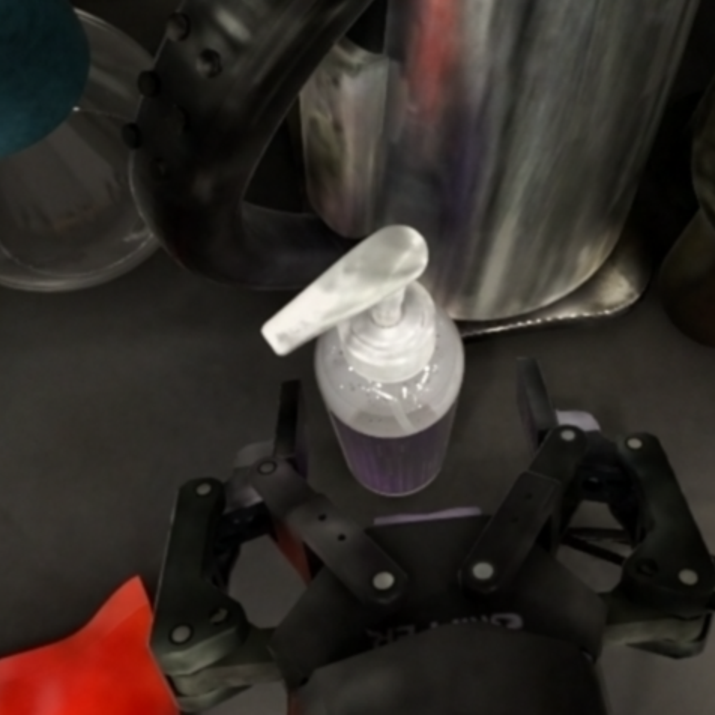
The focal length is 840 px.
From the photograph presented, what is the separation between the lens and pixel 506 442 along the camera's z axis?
1.286 ft

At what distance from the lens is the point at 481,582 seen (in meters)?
0.202

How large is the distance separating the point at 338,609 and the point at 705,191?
19.7 cm

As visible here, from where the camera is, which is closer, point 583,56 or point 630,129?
point 583,56

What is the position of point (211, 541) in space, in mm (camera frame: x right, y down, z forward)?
(-39, 50, 232)

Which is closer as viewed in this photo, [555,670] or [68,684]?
[555,670]

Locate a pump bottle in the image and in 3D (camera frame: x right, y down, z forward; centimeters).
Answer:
(413,352), at (1.5, -0.1, 22.3)

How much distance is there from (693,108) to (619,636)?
0.324 meters

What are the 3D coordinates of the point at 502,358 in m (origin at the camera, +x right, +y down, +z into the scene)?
(0.070, 0.001, 0.404)

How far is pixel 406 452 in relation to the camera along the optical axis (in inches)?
11.34

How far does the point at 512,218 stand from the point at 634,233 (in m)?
0.127

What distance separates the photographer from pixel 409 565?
0.217 metres

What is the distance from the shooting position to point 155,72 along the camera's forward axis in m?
0.233

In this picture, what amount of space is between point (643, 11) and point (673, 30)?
0.027 meters

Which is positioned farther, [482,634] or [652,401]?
[652,401]

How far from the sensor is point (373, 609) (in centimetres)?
20.4

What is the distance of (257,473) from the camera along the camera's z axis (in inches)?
9.71

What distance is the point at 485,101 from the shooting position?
9.76 inches
